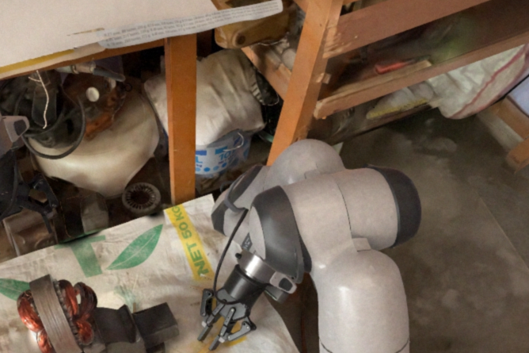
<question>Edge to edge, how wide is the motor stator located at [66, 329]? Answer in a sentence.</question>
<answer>It measures about 130 mm.</answer>
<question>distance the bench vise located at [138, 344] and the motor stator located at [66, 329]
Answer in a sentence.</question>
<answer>The distance is about 208 mm.</answer>
